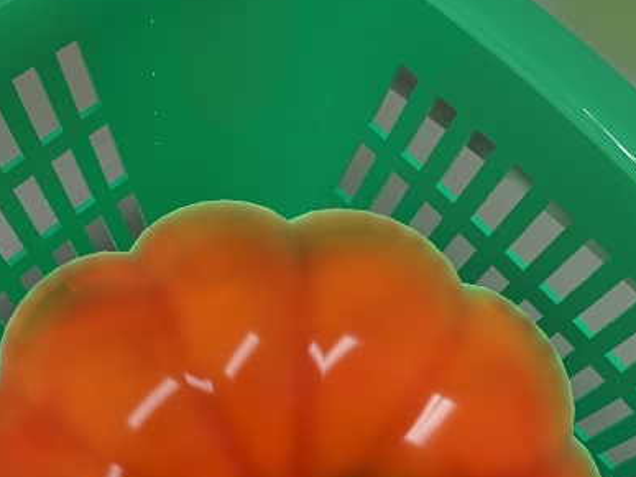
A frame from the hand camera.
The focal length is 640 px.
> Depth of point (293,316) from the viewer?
61 mm
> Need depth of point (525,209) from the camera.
89 mm
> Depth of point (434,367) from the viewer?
63 mm
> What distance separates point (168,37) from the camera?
99 mm
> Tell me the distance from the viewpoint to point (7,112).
85 mm
